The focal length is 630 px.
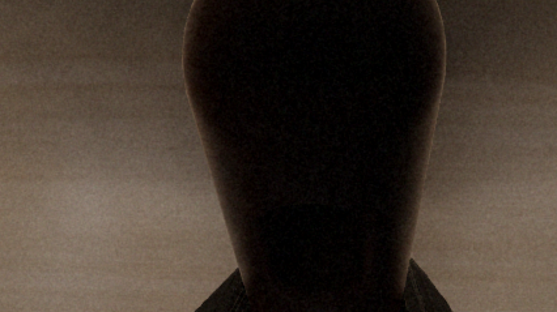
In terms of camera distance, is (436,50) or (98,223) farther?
(98,223)

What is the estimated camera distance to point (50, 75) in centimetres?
8.7

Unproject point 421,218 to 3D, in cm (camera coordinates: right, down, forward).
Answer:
(2.6, 1.1, 11.1)

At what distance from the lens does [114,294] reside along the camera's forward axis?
0.146 meters

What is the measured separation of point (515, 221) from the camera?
0.361 ft

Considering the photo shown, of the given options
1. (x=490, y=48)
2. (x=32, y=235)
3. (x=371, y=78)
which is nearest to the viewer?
(x=371, y=78)

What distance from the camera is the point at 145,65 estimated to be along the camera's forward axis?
84 millimetres

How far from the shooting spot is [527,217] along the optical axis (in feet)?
0.357

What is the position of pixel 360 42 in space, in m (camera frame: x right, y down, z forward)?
(0.005, -0.006, 0.035)

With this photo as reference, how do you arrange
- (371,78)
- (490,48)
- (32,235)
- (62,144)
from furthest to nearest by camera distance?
(32,235) → (62,144) → (490,48) → (371,78)

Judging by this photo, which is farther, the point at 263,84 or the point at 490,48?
the point at 490,48

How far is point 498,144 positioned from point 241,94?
0.218 ft

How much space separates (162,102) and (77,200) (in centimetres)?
3.3

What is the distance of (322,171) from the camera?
3.9 centimetres

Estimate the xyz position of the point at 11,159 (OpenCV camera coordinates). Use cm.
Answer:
(-4.3, 0.1, 10.4)

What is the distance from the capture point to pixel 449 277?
0.425ft

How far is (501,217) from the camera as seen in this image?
109 mm

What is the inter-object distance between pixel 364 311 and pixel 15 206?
8.0 centimetres

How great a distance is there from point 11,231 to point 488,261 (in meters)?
0.092

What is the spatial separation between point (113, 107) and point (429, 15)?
63 millimetres

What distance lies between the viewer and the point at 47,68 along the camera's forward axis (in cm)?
8.6

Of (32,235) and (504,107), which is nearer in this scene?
(504,107)

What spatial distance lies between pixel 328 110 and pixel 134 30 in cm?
5.0
